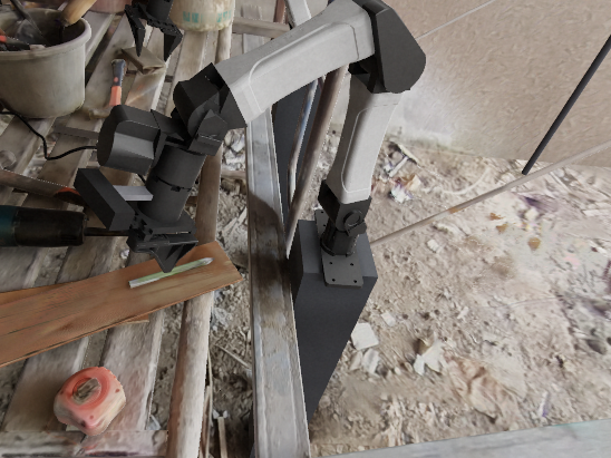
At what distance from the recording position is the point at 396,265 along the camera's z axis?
223.6 centimetres

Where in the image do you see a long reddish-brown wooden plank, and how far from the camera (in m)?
[45,317], 0.618 m

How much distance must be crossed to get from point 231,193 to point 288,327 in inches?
64.24

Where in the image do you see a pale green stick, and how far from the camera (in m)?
(146, 280), 0.692 m

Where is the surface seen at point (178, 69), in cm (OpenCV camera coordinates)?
(-35.3, -44.4, 125.3)

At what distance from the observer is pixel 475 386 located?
1.833 metres

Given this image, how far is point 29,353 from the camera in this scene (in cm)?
57.6

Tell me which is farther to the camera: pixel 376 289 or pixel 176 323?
pixel 376 289

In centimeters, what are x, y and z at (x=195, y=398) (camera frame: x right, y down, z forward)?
(-14.4, 22.2, 58.4)

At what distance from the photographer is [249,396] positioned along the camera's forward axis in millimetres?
1569

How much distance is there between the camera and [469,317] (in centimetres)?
213.0

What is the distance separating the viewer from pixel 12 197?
6.579ft

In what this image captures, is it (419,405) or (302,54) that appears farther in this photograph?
(419,405)

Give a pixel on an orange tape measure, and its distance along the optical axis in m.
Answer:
(83, 400), 0.530 m

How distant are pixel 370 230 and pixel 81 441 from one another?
6.617 ft

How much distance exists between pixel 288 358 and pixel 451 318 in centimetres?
150.3

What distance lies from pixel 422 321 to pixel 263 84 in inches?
68.58

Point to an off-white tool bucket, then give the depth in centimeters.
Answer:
[58,69], 90.8 centimeters

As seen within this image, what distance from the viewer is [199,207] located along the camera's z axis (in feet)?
2.835

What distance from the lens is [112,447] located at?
1.722ft

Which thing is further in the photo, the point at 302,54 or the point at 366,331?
the point at 366,331
